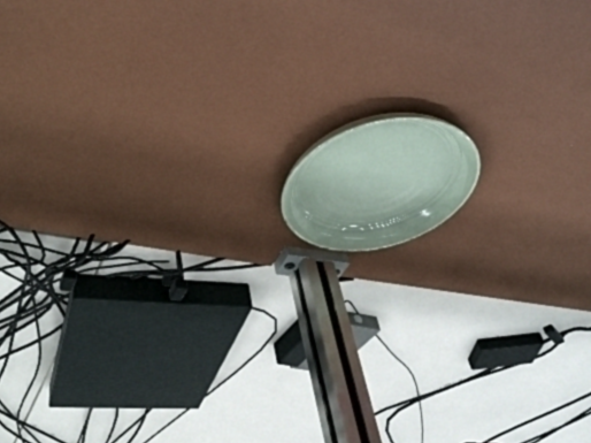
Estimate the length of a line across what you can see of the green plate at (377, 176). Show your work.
Actual size ≈ 19.9 cm
Edges: (282, 213), (477, 149)
Size in pixels = √((477 - 282)² + (213 - 149)²) = 205 px
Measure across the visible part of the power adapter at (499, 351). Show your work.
Actual size ≈ 10.0 cm
Edges: (469, 355), (542, 346)
Size in pixels = √((542 - 469)² + (355 - 346)²) = 74 px
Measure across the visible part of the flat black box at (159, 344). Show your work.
Actual size ≈ 20.9 cm
Edges: (58, 339), (229, 349)
Size in pixels = √((229 - 58)² + (349 - 339)²) = 171 px
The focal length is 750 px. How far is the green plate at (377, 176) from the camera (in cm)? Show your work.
Distance = focal length · actual size / size in pixels = 750 · 19.9 / 205 = 72.8 cm
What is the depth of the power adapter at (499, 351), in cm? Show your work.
Distance = focal length · actual size / size in pixels = 750 · 10.0 / 74 = 101.4 cm
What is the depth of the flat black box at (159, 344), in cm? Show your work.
Distance = focal length · actual size / size in pixels = 750 · 20.9 / 171 = 91.7 cm
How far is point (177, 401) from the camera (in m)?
1.020
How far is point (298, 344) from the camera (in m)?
0.950
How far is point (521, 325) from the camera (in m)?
1.049
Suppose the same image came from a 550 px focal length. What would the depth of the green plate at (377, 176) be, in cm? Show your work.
Distance = focal length · actual size / size in pixels = 550 · 19.9 / 205 = 53.4 cm
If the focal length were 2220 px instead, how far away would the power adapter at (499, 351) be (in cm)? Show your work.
Distance = focal length · actual size / size in pixels = 2220 · 10.0 / 74 = 300.0 cm
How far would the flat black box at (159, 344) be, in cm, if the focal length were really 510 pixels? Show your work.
Distance = focal length · actual size / size in pixels = 510 · 20.9 / 171 = 62.3 cm
